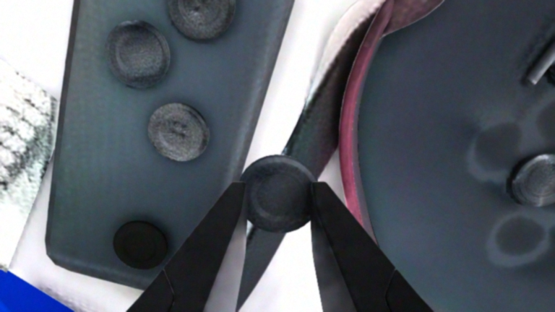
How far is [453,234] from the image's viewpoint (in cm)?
15.1

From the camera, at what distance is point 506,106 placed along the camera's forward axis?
0.133m

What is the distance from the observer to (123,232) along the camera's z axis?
14.1 cm

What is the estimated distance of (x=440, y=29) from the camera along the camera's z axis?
0.125m

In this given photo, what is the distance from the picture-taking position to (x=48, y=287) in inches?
6.50

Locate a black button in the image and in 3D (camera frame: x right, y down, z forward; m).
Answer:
(139,236), at (-0.062, 0.036, 0.143)

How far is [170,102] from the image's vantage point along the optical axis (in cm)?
12.9

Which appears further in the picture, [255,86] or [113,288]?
[113,288]

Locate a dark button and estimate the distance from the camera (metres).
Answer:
(279, 196), 0.095 metres

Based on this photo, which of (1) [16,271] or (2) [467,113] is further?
(1) [16,271]

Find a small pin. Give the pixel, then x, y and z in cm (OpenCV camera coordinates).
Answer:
(548, 57), at (10.6, -3.9, 12.4)

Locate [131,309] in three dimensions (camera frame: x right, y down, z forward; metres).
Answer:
(-0.024, 0.026, 0.053)

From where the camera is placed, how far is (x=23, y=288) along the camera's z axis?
0.620 m

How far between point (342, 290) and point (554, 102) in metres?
0.135

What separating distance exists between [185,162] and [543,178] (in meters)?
0.157

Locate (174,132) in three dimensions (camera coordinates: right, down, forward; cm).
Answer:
(-4.2, -1.0, 13.0)

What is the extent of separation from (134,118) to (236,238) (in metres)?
0.083

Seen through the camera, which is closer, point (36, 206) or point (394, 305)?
point (394, 305)

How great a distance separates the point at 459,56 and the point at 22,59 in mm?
182

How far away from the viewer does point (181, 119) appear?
0.128 meters
